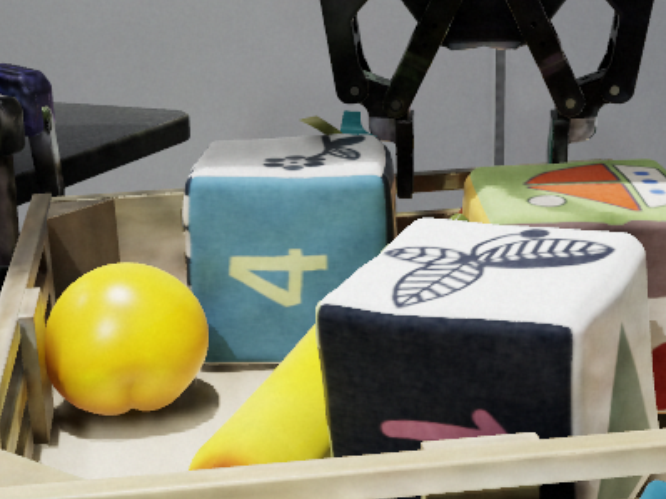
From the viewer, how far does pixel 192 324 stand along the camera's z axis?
44.7cm

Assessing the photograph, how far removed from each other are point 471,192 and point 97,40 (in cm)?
129.6

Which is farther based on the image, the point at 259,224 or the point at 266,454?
the point at 259,224

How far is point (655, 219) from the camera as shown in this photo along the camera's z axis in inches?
16.53

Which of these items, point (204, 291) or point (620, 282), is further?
point (204, 291)

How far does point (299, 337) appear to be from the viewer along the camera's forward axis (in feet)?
1.62

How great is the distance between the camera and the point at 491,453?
317 mm

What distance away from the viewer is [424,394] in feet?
1.15

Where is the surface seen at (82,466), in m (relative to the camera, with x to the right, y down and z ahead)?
(-0.086, 0.075, 0.421)

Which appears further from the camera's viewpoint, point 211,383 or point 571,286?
point 211,383

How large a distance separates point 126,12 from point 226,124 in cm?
19.9

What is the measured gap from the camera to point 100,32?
1675mm

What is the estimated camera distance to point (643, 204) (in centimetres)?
43.1

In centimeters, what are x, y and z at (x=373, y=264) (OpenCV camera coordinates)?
(1.2, 0.5, 37.9)

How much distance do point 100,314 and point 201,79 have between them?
124.6 cm

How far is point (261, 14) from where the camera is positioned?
1.61 metres

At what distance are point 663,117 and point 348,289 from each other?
1223mm
